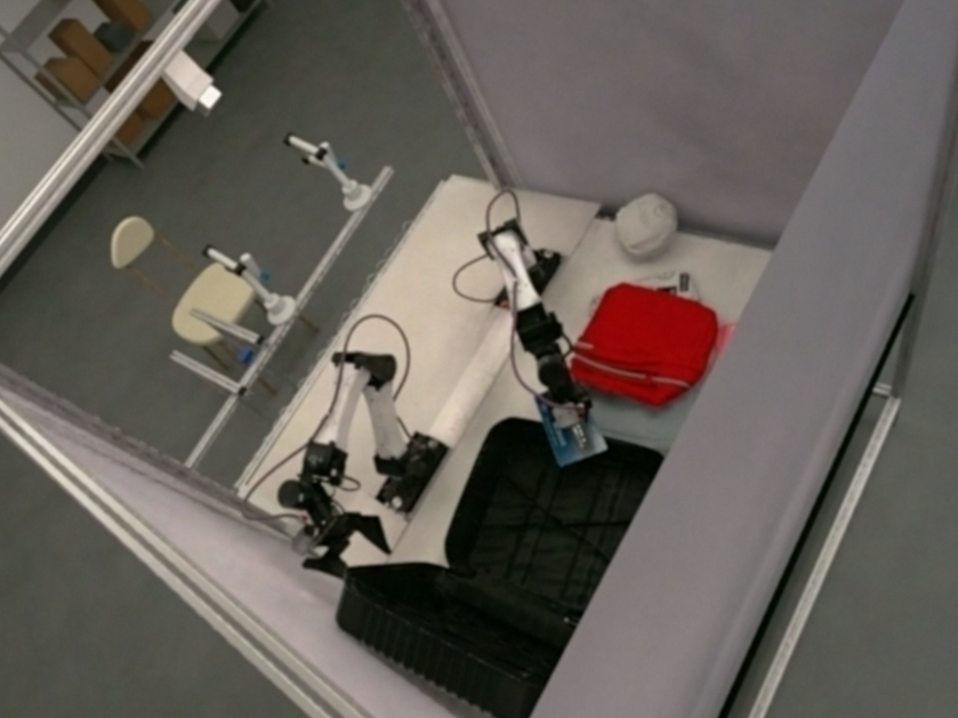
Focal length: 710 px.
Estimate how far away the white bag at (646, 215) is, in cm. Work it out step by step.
Physical size ≈ 16.5 cm
Opposite edges: (646, 194), (646, 256)
Size in pixels = 256 - 194 = 62 px
Depth = focal length · physical size / size in pixels = 710 · 16.5 / 62 = 189.0 cm
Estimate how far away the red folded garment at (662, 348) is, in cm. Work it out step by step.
Physical size ≈ 29.1 cm
Opposite edges: (587, 325), (707, 363)
Size in pixels = √((707 - 587)² + (363 - 325)²) = 126 px
Depth = focal length · physical size / size in pixels = 710 · 29.1 / 126 = 164.0 cm
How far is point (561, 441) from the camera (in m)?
1.532
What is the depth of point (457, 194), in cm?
224.9
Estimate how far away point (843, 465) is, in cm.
209.7
